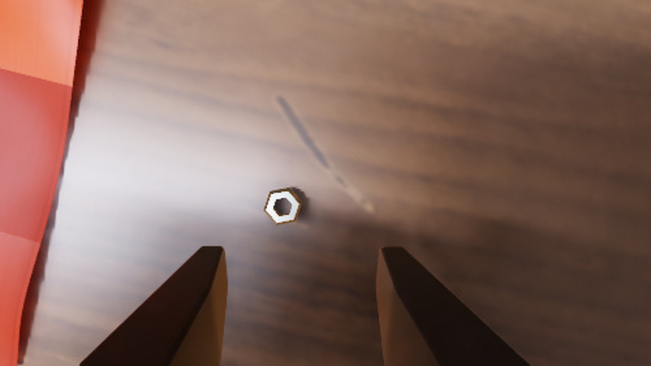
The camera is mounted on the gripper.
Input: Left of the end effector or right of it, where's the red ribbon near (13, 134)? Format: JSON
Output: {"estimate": "left"}
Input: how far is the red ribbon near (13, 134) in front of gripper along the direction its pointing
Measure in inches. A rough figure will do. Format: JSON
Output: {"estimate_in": 2}
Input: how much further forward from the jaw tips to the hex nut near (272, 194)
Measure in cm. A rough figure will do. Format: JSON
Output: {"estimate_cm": 3}
